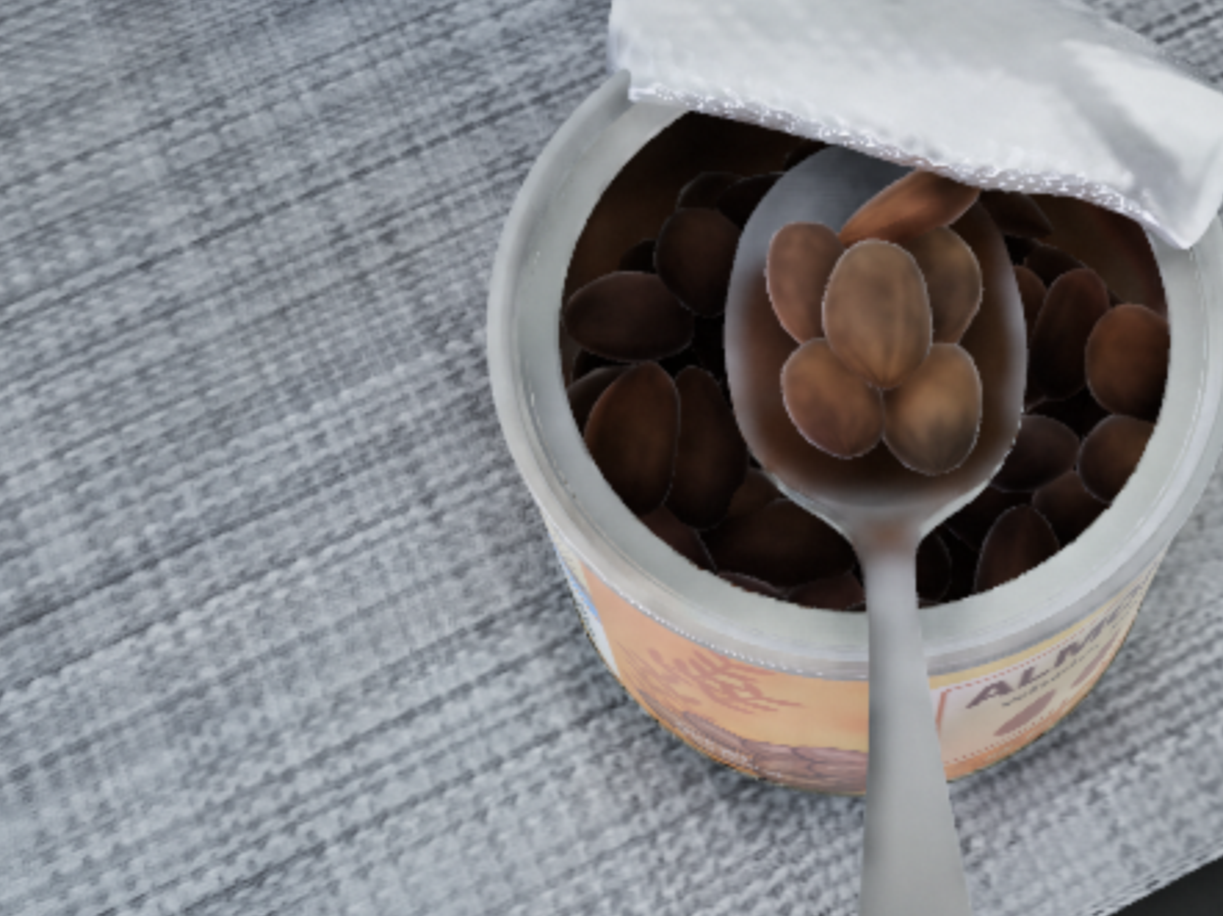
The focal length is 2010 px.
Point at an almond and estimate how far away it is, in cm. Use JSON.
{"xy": [944, 386], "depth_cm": 22.1}
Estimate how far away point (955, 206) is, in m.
0.238
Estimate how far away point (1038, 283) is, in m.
0.259
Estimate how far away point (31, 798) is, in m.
0.270
